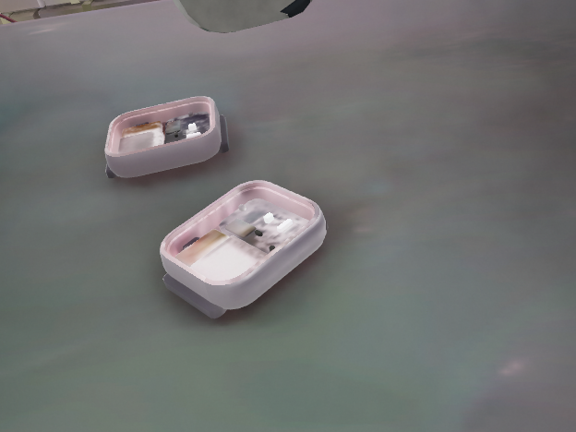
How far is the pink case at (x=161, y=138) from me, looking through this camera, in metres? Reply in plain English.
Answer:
Looks like 0.272m.
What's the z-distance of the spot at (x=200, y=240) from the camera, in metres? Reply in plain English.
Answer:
Roughly 0.214m from the viewpoint.
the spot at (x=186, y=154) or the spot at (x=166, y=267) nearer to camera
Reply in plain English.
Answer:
Closer: the spot at (x=166, y=267)
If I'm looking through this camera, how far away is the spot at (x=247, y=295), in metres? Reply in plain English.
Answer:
Estimated at 0.193m.
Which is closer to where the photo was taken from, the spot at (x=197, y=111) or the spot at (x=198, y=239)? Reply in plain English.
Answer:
It's the spot at (x=198, y=239).
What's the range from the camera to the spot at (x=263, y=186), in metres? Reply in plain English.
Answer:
Roughly 0.227m.
